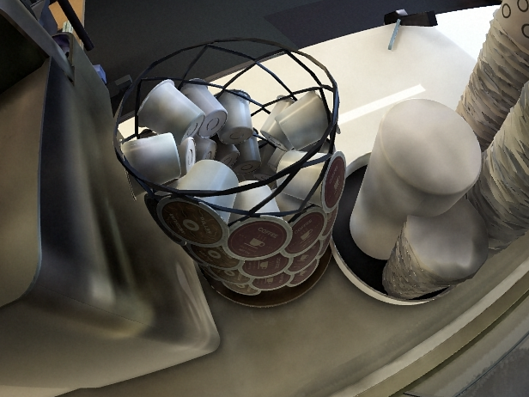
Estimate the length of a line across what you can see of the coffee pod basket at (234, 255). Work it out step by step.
Real size ≈ 16.5 cm
Edge pixels: (128, 184), (345, 162)
Apparent size = sqrt((345 - 128)^2 + (184 - 162)^2) = 218 px
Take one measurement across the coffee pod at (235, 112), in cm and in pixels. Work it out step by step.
Real size ≈ 5.3 cm
Edge pixels: (235, 95), (235, 144)
Apparent size = 144 - 95 = 49 px
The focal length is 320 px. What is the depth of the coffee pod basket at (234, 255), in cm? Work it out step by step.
Depth = focal length * real size / apparent size = 320 * 16.5 / 218 = 24.2 cm
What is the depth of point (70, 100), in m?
0.212
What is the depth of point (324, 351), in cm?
36.3
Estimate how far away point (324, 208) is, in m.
0.231
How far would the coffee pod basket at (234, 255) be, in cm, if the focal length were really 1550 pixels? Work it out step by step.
Depth = focal length * real size / apparent size = 1550 * 16.5 / 218 = 117.3 cm
